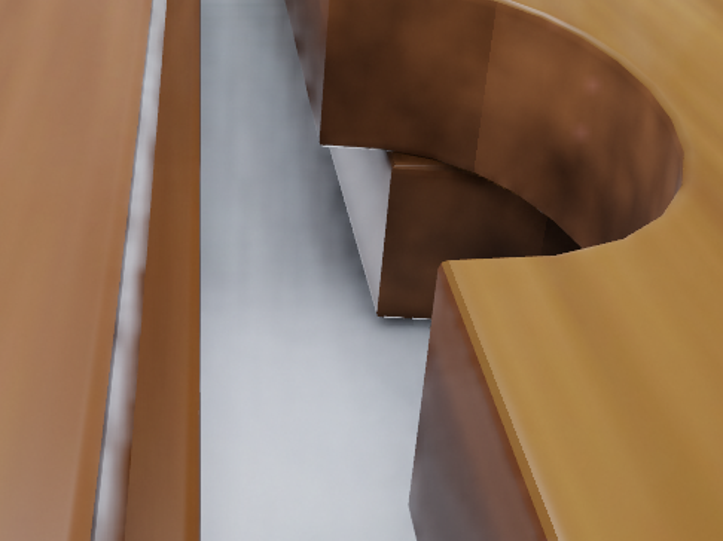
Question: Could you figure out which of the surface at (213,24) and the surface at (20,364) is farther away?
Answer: surface at (213,24)

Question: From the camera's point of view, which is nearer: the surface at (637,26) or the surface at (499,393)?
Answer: surface at (499,393)

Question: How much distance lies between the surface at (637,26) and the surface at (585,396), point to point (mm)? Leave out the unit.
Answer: 79

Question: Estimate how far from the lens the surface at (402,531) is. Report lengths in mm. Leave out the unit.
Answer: 136

